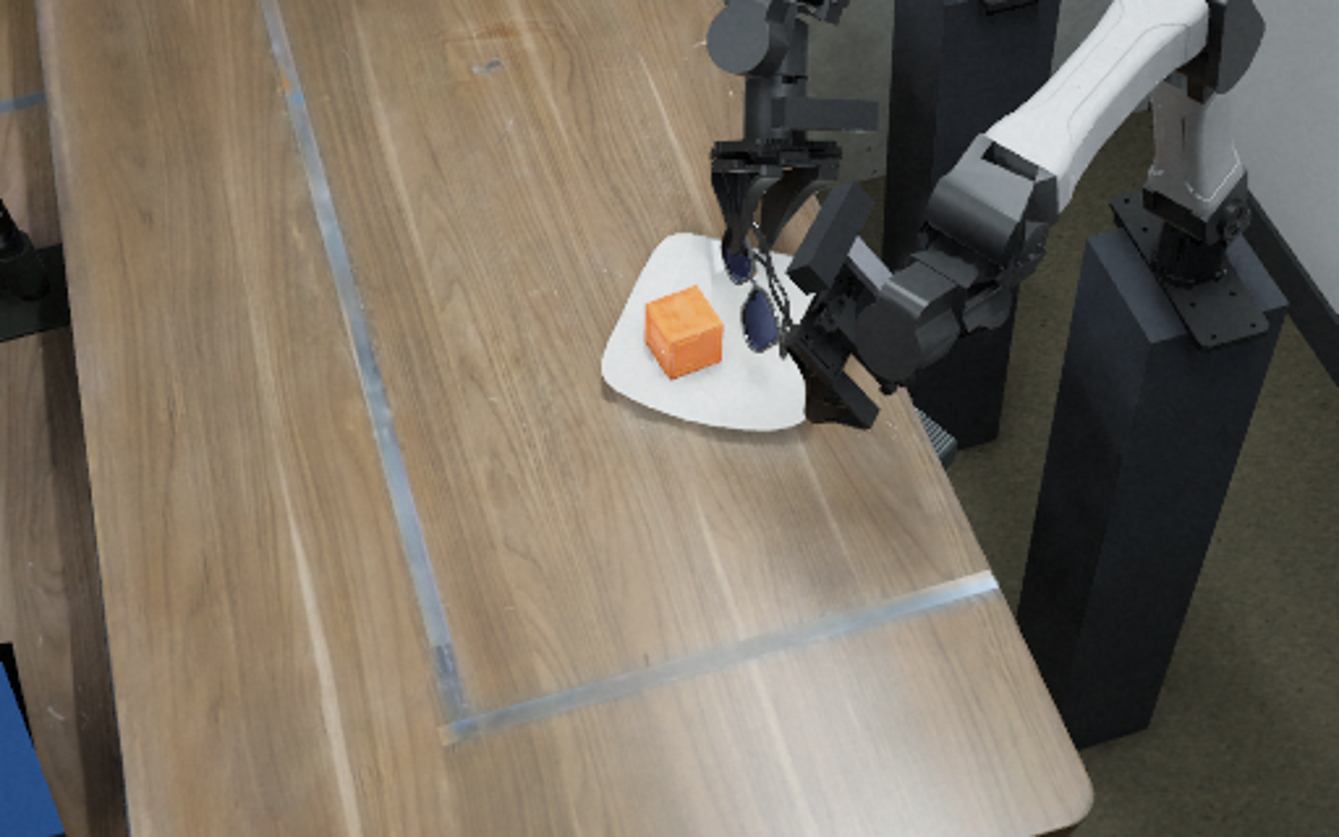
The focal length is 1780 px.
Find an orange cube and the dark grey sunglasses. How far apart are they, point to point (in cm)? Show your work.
Orange cube: at (681, 338), depth ~ 159.8 cm
Dark grey sunglasses: at (767, 323), depth ~ 158.7 cm
Gap across the image ~ 7.8 cm
Depth gap = 159.8 - 158.7 = 1.1 cm
Straight-line distance = sqrt(gap across the image**2 + depth gap**2) = sqrt(7.8**2 + 1.1**2) = 7.9 cm
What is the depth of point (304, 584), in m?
1.543
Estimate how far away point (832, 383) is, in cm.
134.2
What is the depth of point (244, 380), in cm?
168.3
